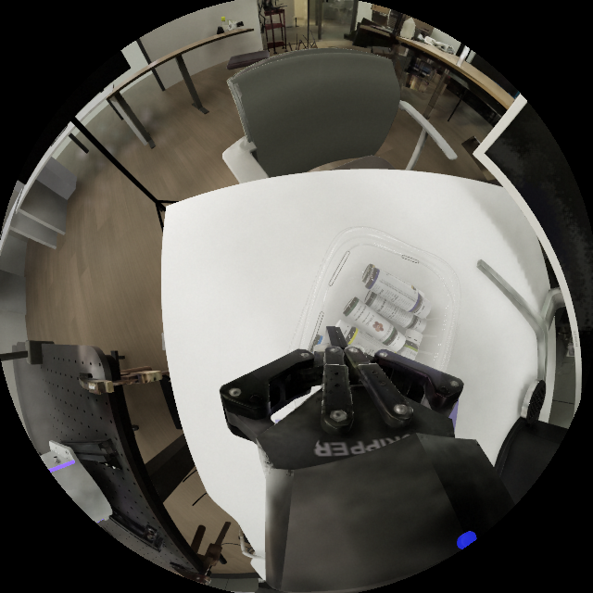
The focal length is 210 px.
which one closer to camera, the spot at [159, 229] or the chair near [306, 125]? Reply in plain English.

Comparing how far the spot at [159, 229] and the chair near [306, 125] are from the camera, the nearer is the chair near [306, 125].

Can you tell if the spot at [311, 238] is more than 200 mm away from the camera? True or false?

True.

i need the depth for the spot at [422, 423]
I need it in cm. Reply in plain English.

The camera is separated from the spot at [422, 423] by 6.2 cm.

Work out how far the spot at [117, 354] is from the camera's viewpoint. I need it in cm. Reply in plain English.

The spot at [117, 354] has a depth from the camera of 88.7 cm.

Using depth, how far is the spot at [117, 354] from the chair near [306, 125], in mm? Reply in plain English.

distance from the spot at [117, 354] to the chair near [306, 125] is roughly 1429 mm

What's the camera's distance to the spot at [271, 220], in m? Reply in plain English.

Relative to the camera, the spot at [271, 220] sits at a depth of 0.257 m.

